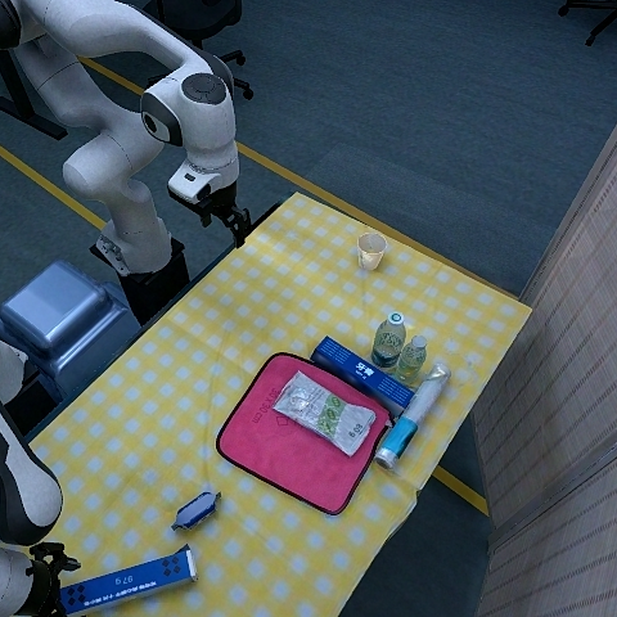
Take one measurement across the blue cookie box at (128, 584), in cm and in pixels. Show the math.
Physical size ≈ 6.0 cm
Edge pixels: (123, 569), (134, 600)
Size in pixels = √((134 − 123)² + (600 − 569)²) = 33 px
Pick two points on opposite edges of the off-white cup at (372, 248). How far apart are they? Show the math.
Physical size ≈ 9.4 cm
Edge pixels: (372, 232), (372, 269)
Size in pixels = 269 − 232 = 37 px
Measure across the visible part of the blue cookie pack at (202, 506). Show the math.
Physical size ≈ 11.5 cm
Edge pixels: (172, 529), (221, 493)
Size in pixels = √((221 − 172)² + (529 − 493)²) = 61 px
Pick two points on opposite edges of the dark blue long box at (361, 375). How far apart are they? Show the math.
Physical size ≈ 23.1 cm
Edge pixels: (318, 345), (406, 406)
Size in pixels = √((406 − 318)² + (406 − 345)²) = 107 px
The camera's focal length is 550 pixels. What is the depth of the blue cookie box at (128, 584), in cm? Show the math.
Depth = focal length × physical size / size in pixels = 550 × 6.0 / 33 = 100.0 cm
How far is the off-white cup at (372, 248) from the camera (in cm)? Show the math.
Depth = focal length × physical size / size in pixels = 550 × 9.4 / 37 = 139.7 cm
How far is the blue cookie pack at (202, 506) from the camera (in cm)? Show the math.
Depth = focal length × physical size / size in pixels = 550 × 11.5 / 61 = 103.7 cm
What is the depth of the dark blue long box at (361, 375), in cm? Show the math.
Depth = focal length × physical size / size in pixels = 550 × 23.1 / 107 = 118.7 cm
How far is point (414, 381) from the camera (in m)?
1.24
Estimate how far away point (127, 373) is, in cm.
130.4
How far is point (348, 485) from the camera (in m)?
1.11
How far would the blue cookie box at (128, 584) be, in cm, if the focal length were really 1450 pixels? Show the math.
Depth = focal length × physical size / size in pixels = 1450 × 6.0 / 33 = 263.6 cm
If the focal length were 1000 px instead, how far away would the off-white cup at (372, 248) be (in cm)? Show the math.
Depth = focal length × physical size / size in pixels = 1000 × 9.4 / 37 = 254.1 cm
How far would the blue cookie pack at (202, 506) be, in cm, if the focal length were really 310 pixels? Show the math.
Depth = focal length × physical size / size in pixels = 310 × 11.5 / 61 = 58.4 cm
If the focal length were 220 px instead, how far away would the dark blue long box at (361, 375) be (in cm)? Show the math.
Depth = focal length × physical size / size in pixels = 220 × 23.1 / 107 = 47.5 cm
